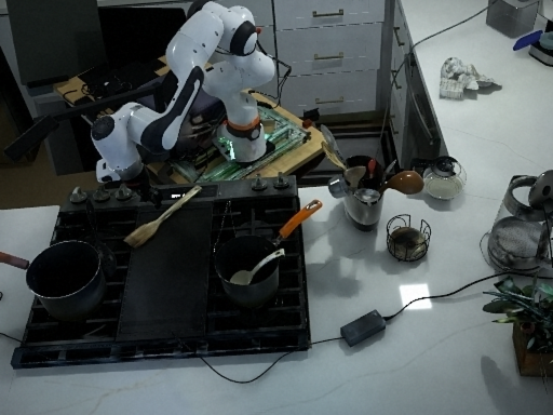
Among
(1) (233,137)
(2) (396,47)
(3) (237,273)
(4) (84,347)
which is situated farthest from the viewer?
(2) (396,47)

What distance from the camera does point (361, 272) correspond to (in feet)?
5.917

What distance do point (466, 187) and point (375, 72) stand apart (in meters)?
1.513

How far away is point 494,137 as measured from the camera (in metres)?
2.153

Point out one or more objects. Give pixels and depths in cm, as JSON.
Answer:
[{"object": "black stovetop grate", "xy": [95, 321], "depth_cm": 171.9}, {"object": "large dark pot", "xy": [70, 271], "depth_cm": 181.7}, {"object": "dark grey pot", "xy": [257, 293], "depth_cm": 166.3}, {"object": "light wooden spatula", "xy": [134, 242], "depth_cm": 190.5}, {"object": "potted plant", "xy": [531, 337], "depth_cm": 146.6}, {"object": "black griddle plate", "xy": [165, 268], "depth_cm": 183.5}]

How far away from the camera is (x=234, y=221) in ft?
6.595

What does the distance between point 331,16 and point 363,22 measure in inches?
6.44

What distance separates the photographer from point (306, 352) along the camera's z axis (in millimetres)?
1640

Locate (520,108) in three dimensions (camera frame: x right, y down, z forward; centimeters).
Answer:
(85.1, -34.5, 224.8)

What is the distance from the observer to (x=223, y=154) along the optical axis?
2.405 metres

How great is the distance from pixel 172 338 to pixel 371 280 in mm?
562

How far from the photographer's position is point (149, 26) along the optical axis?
9.443 ft

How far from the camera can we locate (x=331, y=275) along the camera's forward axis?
1806mm

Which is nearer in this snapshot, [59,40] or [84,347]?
[84,347]

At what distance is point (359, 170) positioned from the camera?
1.702m

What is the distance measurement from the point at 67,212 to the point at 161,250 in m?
0.363

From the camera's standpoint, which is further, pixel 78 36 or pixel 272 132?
pixel 78 36

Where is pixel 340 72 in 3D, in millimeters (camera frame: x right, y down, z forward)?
(336, -703, 3364)
